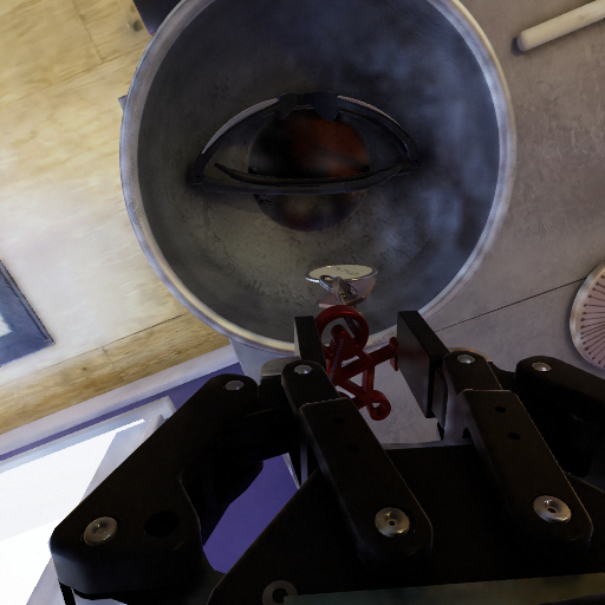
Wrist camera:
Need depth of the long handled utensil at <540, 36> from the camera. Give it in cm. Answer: Estimated at 28.1 centimeters.
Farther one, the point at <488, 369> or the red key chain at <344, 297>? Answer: The red key chain at <344, 297> is the farther one.
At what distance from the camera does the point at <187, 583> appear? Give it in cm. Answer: It's 7.7 centimeters away.
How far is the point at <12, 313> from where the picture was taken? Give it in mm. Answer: 1090 millimeters or so.
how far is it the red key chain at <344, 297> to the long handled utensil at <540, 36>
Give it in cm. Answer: They're about 22.5 centimeters apart.
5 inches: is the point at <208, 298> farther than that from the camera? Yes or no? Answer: yes
